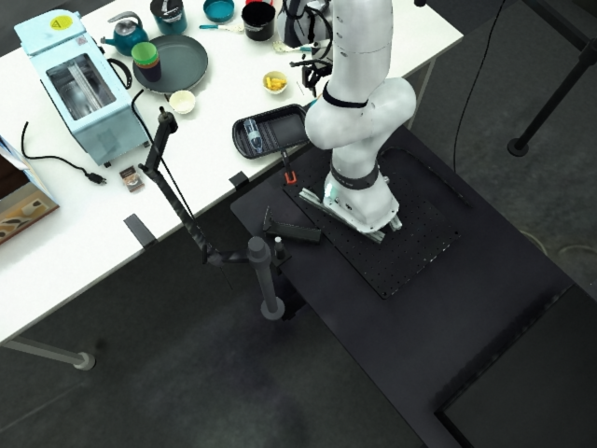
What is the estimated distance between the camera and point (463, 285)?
1253mm

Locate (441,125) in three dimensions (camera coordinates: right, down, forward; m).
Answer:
(0.757, -0.520, 2.428)

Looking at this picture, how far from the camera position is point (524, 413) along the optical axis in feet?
3.393

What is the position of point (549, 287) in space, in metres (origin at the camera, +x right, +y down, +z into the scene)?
(0.685, 0.174, 1.245)

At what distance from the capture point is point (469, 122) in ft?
7.984

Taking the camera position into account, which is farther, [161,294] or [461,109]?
[461,109]

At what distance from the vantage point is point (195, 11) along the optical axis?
1.700m

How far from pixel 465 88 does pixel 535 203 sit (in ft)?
2.455

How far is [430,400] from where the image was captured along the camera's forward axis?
1134 mm

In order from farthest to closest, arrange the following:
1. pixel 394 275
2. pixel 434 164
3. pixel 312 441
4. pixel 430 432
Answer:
pixel 312 441, pixel 434 164, pixel 394 275, pixel 430 432

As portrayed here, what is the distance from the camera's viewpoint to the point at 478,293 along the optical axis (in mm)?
1242

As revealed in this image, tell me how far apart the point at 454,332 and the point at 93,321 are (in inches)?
61.25

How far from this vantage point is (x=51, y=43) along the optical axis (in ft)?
4.491

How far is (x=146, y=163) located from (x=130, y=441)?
1.440 metres

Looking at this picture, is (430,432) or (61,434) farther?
(61,434)

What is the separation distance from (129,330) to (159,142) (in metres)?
1.374

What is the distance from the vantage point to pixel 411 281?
1260 millimetres
